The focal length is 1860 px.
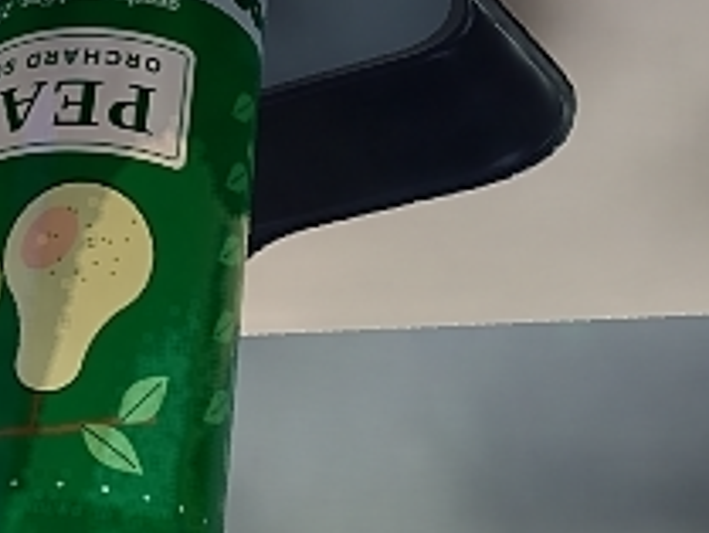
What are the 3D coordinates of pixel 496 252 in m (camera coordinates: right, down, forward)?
(0.036, -0.003, 0.476)

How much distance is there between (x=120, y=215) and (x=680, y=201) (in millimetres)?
182

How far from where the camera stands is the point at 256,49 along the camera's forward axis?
1.133 ft

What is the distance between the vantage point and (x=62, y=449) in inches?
11.40

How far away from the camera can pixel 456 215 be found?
459 mm

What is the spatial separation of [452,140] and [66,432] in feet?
0.415

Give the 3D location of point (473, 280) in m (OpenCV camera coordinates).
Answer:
(0.031, 0.004, 0.491)

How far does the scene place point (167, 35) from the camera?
0.326m

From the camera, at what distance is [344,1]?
37.1 centimetres

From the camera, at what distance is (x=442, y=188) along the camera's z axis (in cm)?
39.0

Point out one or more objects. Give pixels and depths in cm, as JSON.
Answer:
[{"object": "green soda can", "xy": [22, 497], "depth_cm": 28.6}]

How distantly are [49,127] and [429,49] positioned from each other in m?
0.099

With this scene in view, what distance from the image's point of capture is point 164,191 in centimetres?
31.3

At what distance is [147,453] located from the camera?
0.294 meters
